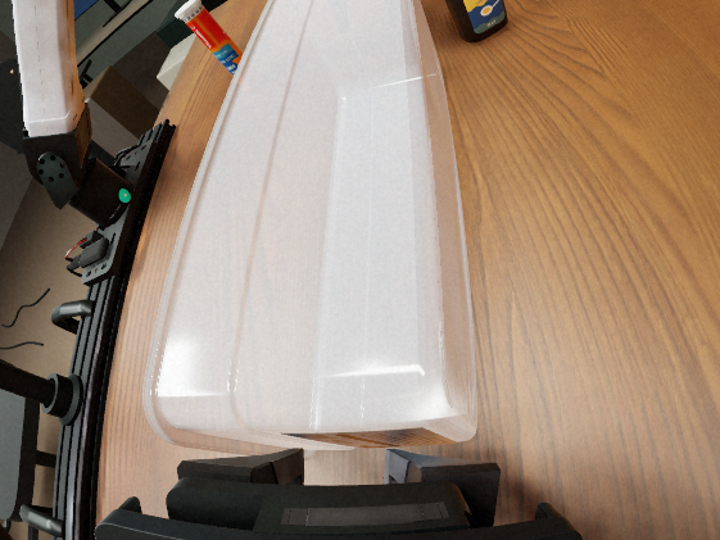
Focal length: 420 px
Q: how far away is the clear plastic container seen at [368, 300] from the camera in this shot
A. 12 centimetres B. 23 centimetres C. 44 centimetres
A: A.
Q: What depth does the camera see the dark brown bottle seen at [475, 7] at?
A. 6 centimetres B. 10 centimetres C. 17 centimetres D. 29 centimetres
A: D.
Q: How far is the orange container seen at [222, 53] from where the picture was taken?
A. 41 centimetres B. 63 centimetres
A: A.
